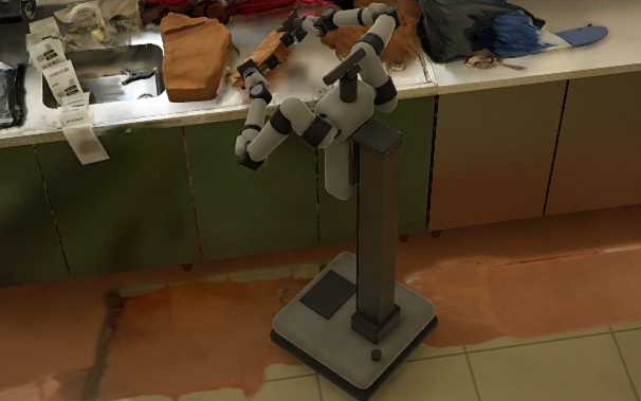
depth reading for the dark red cloth @ (281,2)	4.7 m
the blue cloth @ (511,35) depth from viewpoint	4.5 m
the surface at (513,127) depth	4.7 m
the surface at (115,84) z-depth	4.6 m
